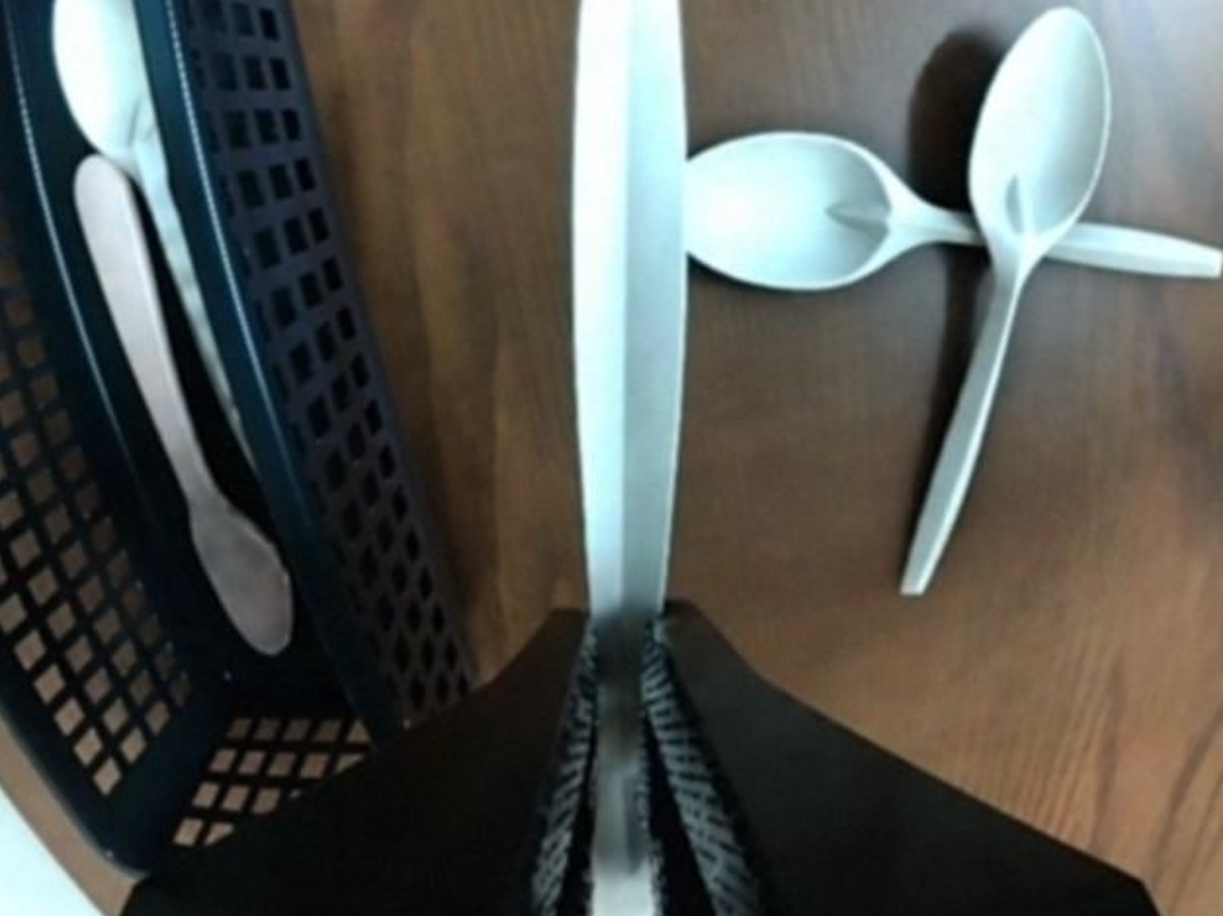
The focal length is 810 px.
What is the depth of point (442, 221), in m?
0.202
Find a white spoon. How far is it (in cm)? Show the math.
Position in the image: (825, 196)
Edges: (836, 138), (836, 285)
Span in pixels = 285 - 138 = 147 px
Real span ≈ 3.5 cm
Depth = focal length * real span / span in pixels = 810 * 3.5 / 147 = 19.3 cm
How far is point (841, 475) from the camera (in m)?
0.215
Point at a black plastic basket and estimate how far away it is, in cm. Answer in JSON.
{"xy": [323, 450], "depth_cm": 15.9}
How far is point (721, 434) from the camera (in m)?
0.214
